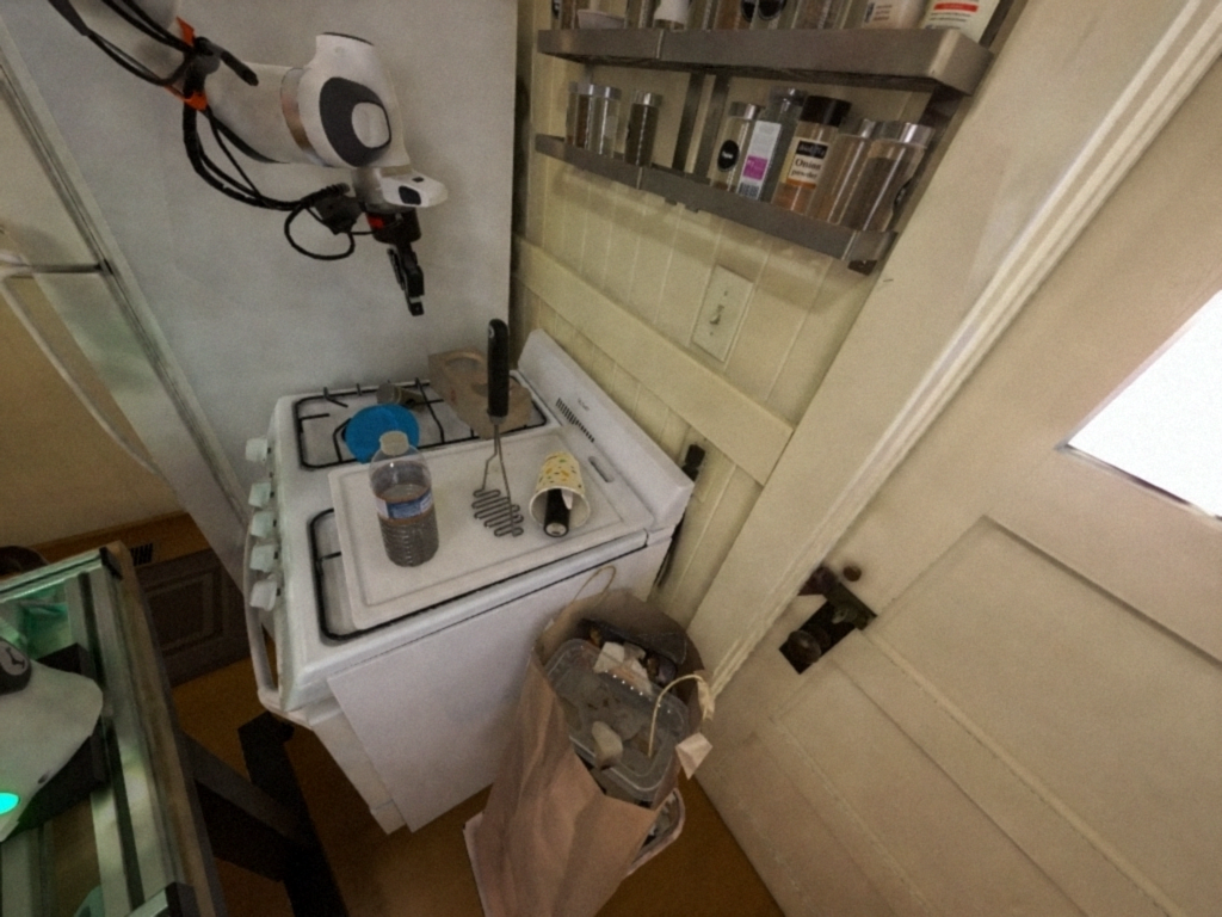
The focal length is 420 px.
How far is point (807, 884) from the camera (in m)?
0.959
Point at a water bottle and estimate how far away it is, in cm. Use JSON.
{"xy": [412, 508], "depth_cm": 48.2}
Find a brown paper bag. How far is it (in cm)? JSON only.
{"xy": [588, 838], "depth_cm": 47.4}
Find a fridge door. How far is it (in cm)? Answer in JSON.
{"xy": [185, 462], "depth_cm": 85.0}
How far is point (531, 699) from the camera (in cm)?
60.1
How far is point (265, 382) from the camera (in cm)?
84.7
